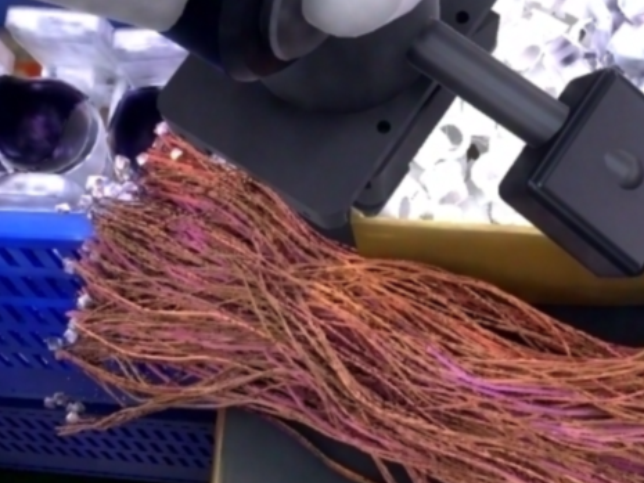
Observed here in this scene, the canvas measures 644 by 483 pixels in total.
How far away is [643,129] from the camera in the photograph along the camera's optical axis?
0.30 metres

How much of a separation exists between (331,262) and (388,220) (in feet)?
0.20

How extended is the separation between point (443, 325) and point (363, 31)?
0.38m

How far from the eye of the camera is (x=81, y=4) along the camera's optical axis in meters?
0.20

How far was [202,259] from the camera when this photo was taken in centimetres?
66.8

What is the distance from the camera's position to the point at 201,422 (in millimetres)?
1109

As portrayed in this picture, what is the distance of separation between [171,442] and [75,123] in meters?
0.37

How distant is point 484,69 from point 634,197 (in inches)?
2.02

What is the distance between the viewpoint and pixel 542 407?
1.895 feet

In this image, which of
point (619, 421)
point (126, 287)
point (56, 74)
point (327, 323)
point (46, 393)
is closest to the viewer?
point (619, 421)

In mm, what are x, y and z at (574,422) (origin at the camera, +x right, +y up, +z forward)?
(126, -91, 576)

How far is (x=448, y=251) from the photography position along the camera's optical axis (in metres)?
0.59

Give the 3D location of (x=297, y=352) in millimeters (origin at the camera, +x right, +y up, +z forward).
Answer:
(-13, -60, 619)

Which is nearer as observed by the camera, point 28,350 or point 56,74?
point 28,350

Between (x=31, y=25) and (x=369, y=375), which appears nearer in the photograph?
(x=369, y=375)

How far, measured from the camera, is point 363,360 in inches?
23.74

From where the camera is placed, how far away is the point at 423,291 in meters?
0.59

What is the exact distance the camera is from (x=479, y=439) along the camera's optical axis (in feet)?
1.91

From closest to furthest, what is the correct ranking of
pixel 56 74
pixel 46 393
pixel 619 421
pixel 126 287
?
pixel 619 421 < pixel 126 287 < pixel 46 393 < pixel 56 74

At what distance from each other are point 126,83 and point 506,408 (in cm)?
75.3

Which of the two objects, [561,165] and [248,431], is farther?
[248,431]

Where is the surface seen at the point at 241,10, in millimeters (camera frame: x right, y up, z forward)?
(-15, 43, 214)

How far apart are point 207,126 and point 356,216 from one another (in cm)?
24.4
